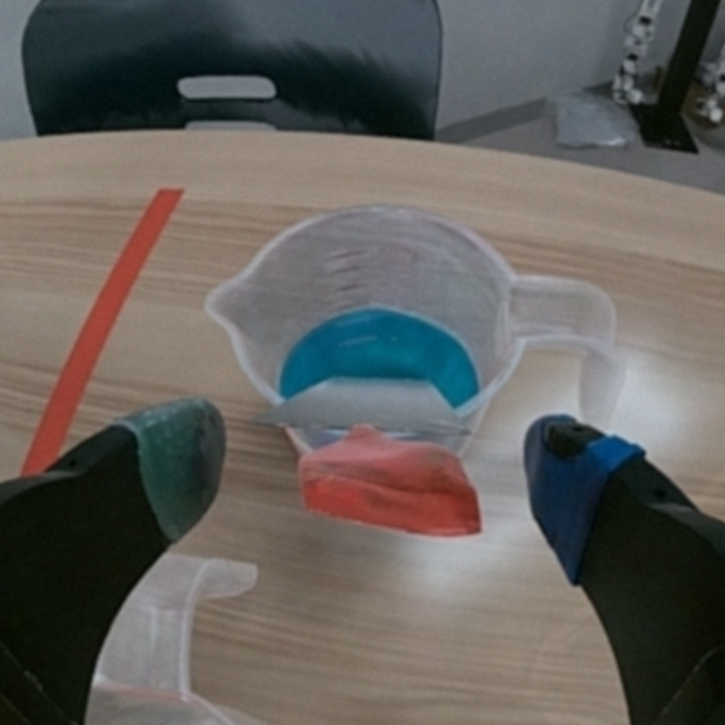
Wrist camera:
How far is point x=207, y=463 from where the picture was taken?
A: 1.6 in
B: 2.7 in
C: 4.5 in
C: 4.5 in
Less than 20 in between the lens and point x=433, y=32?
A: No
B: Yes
B: Yes
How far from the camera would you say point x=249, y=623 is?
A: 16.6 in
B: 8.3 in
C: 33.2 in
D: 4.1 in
B: 8.3 in
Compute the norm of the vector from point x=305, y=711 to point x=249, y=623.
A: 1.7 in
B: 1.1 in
A: 1.7 in
